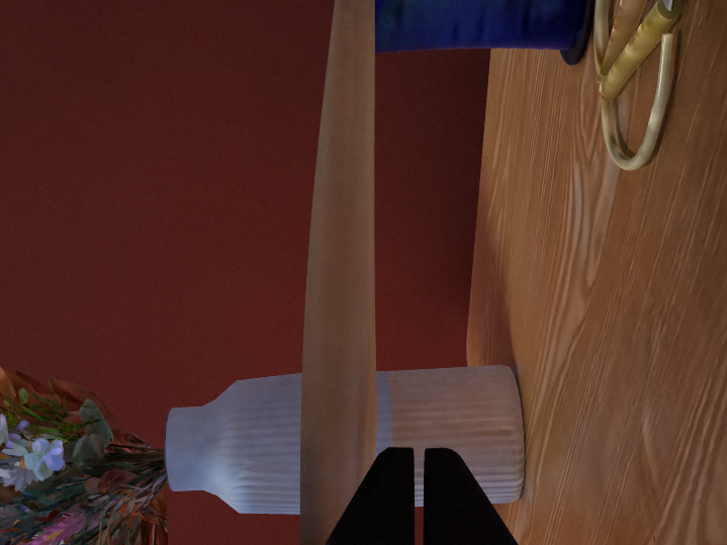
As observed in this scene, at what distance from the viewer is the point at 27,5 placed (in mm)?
964

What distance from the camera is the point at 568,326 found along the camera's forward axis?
1.624 feet

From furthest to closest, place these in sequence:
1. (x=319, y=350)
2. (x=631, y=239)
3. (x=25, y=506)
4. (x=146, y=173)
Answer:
(x=146, y=173) > (x=25, y=506) > (x=631, y=239) > (x=319, y=350)

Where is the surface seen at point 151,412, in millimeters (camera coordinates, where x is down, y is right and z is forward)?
(145, -221, 1025)

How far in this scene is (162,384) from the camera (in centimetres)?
102.1

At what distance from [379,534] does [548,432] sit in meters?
0.504

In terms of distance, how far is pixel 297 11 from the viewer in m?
0.966

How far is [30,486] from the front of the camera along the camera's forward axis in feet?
2.095

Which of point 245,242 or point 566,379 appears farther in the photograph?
point 245,242

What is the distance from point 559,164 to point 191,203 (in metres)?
0.562

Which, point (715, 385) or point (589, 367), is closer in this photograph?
point (715, 385)

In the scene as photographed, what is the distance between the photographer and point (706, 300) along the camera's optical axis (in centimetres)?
29.5

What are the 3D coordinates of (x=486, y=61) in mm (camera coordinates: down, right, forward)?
(-211, 123, 975)

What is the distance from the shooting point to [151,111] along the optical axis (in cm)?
98.0

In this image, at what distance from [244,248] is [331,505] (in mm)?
905

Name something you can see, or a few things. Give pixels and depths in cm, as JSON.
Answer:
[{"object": "gold scissors", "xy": [614, 55], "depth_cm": 37.2}]

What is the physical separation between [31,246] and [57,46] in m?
0.199

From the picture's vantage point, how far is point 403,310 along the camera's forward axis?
39.84 inches
